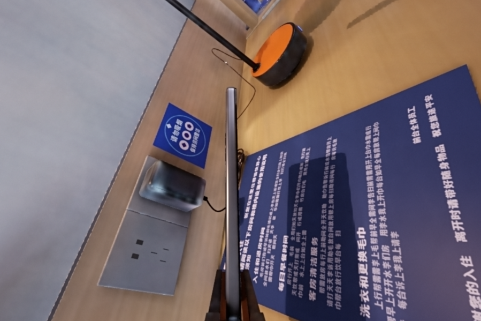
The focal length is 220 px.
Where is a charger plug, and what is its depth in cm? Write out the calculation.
Position in the image: (189, 188)
Opposite edges: (145, 175), (207, 199)
Size in the image = sqrt((207 - 145)^2 + (199 - 175)^2) = 66 px
Real size ≈ 9.2 cm
Distance from the camera = focal length * real size / size in the image = 220 * 9.2 / 66 = 30.7 cm
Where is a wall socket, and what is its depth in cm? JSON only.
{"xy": [121, 271], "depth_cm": 24.2}
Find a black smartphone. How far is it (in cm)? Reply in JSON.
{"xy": [234, 295], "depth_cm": 11.5}
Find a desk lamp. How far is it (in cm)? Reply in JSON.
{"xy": [288, 47], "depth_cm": 33.8}
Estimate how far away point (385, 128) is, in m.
0.201
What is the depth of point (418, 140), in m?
0.175
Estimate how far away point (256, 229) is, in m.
0.286
